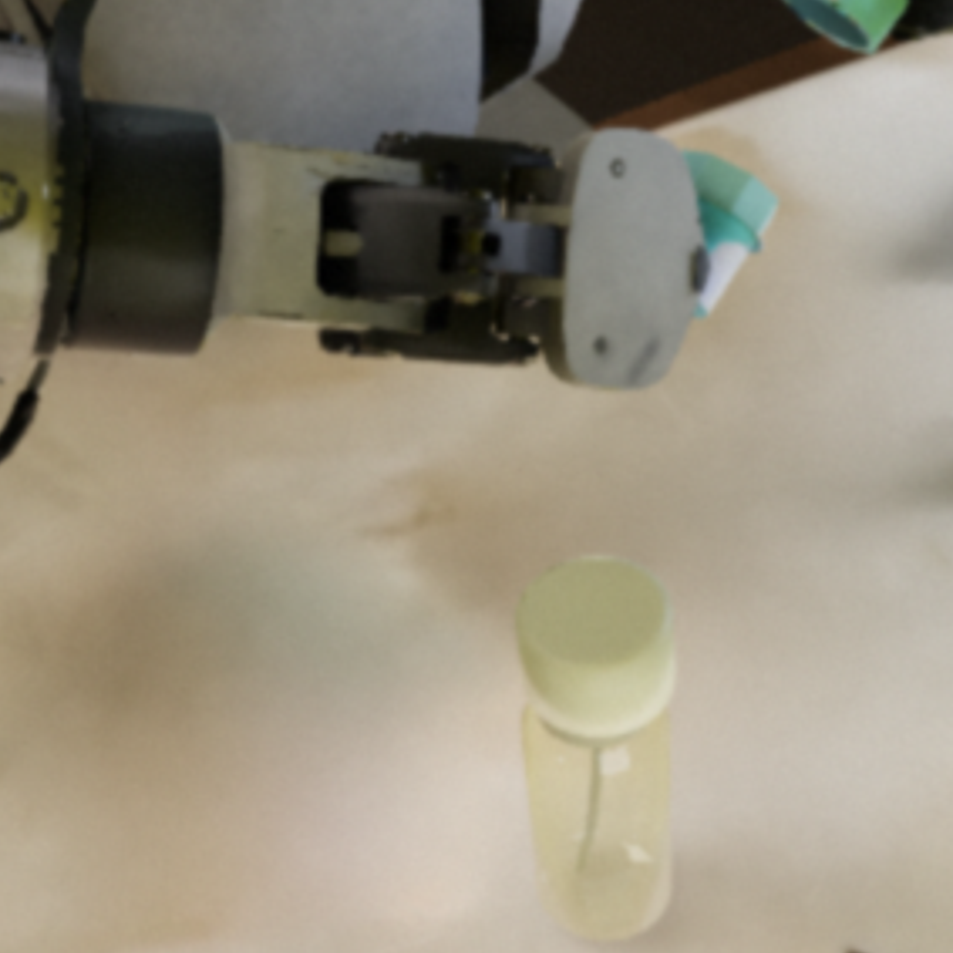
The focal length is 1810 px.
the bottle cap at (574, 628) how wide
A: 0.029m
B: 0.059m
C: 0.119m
A
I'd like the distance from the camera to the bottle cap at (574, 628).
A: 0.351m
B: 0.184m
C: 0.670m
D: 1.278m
A
